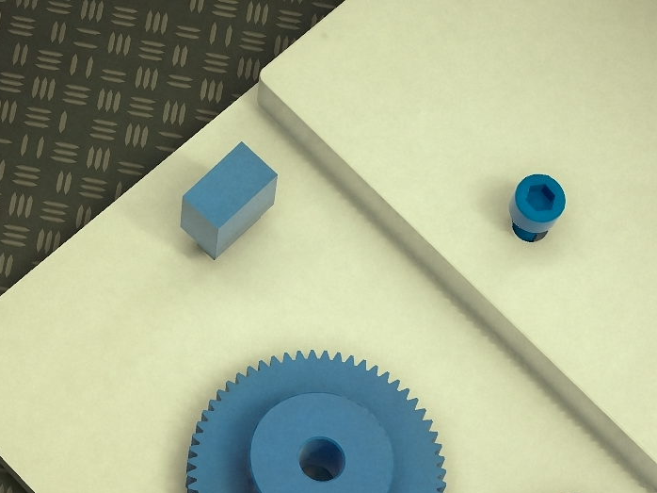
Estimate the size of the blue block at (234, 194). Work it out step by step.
Physical span ≈ 2.7 cm
Endpoints: (190, 236), (267, 164)
Span in the image = sqrt((267 - 190)^2 + (236 - 164)^2) = 105 px
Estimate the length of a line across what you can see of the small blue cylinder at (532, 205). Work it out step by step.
Physical span ≈ 1.3 cm
Endpoints: (513, 193), (556, 221)
Span in the image = sqrt((556 - 513)^2 + (221 - 193)^2) = 51 px
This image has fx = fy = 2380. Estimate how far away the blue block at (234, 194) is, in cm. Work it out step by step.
Depth = focal length * physical span / span in the image = 2380 * 2.7 / 105 = 61.2 cm
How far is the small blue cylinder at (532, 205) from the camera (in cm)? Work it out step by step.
Depth = focal length * physical span / span in the image = 2380 * 1.3 / 51 = 60.7 cm
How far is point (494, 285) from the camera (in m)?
0.586
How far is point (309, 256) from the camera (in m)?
0.600
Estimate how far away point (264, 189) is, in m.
0.579
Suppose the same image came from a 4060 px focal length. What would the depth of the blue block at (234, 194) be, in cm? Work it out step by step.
Depth = focal length * physical span / span in the image = 4060 * 2.7 / 105 = 104.4 cm
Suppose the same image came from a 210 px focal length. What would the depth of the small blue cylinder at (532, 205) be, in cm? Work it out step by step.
Depth = focal length * physical span / span in the image = 210 * 1.3 / 51 = 5.4 cm
